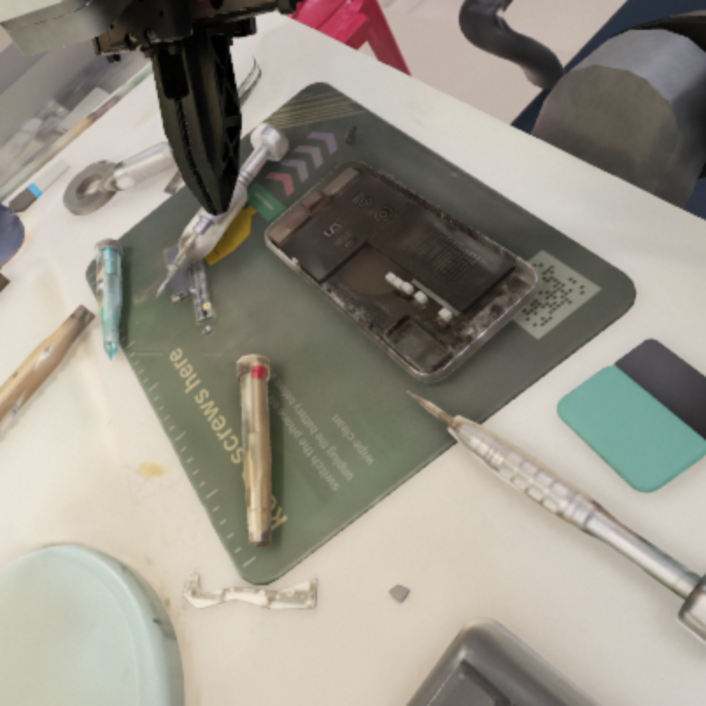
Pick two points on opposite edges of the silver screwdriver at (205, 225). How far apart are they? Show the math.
Real size ~ 12.2 cm
Endpoints: (157, 291), (278, 129)
Size in the image = sqrt((278 - 157)**2 + (291 - 129)**2) = 202 px
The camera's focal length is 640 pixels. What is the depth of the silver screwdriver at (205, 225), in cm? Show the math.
Depth = focal length * real size / size in the image = 640 * 12.2 / 202 = 38.7 cm
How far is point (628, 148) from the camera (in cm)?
35.4
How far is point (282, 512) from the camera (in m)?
0.277
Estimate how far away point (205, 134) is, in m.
0.275
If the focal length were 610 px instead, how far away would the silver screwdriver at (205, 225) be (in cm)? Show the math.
Depth = focal length * real size / size in the image = 610 * 12.2 / 202 = 36.8 cm
